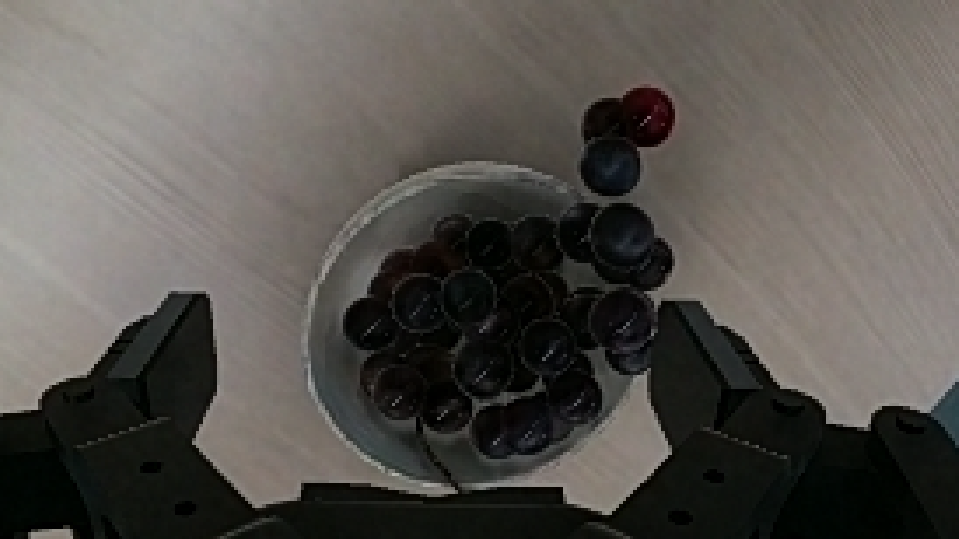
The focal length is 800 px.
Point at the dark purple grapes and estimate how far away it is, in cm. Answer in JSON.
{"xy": [428, 313], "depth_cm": 25.1}
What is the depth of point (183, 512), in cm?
7.9
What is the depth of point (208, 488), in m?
0.081
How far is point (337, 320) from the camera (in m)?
0.287
